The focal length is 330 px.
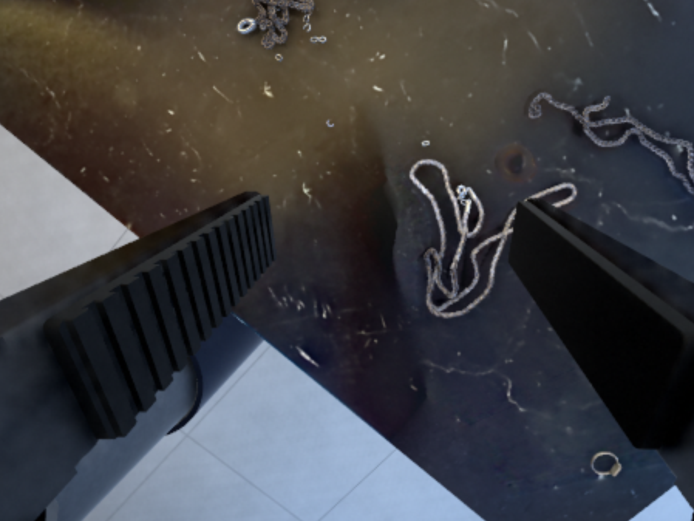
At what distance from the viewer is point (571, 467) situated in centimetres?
21.2

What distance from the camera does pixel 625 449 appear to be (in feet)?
0.661

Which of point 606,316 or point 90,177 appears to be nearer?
point 606,316

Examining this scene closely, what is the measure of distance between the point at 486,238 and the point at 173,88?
0.668 ft

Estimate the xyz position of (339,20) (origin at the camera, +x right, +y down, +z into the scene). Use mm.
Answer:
(-1, -134, 178)

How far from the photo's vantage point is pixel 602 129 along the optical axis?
0.161m

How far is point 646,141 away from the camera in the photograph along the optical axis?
0.156 m

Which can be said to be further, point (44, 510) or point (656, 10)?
point (656, 10)

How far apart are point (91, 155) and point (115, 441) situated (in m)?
0.280

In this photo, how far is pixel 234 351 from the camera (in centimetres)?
55.3

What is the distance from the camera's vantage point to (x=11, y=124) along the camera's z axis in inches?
9.05

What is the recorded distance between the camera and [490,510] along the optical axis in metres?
0.232

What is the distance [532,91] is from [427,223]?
0.096m

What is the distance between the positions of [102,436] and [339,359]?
180mm

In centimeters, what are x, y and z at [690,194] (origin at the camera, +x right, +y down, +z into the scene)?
(20.7, -4.0, 15.8)

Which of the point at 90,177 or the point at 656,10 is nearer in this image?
the point at 656,10

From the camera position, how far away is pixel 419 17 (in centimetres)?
16.9
